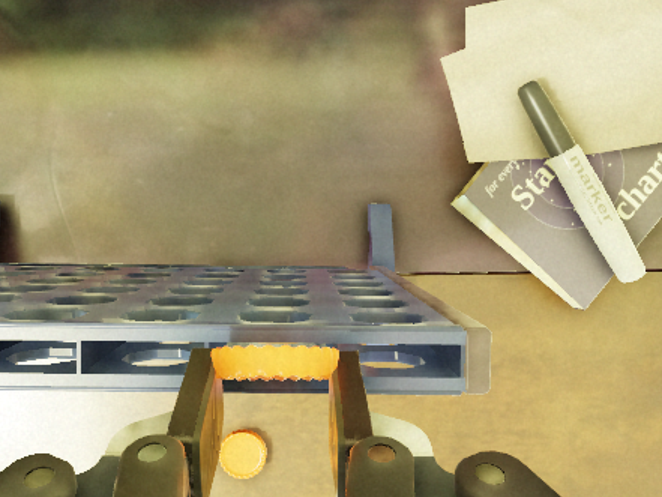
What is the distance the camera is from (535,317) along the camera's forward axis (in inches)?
16.74

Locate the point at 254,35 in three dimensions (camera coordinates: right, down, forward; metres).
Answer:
(-0.054, -0.145, 0.414)

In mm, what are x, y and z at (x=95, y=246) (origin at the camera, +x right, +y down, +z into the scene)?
(-160, -1, 407)

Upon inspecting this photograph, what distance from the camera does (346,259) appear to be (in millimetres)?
417

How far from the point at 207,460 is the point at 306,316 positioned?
70mm

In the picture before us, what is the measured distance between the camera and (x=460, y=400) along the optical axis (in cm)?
42.5

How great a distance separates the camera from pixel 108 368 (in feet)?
0.564

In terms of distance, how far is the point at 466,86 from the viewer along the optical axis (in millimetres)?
393

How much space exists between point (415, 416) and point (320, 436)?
0.215 ft

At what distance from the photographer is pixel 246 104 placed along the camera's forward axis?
16.29 inches

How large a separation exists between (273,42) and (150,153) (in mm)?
112

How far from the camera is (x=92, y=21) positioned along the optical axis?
40.8cm

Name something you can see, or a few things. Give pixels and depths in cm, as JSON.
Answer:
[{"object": "blue rack", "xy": [278, 305], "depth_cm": 23.1}, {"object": "marker", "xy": [604, 236], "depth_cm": 38.2}, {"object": "orange disc", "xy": [234, 361], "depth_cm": 14.0}]

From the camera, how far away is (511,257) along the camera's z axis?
16.65 inches
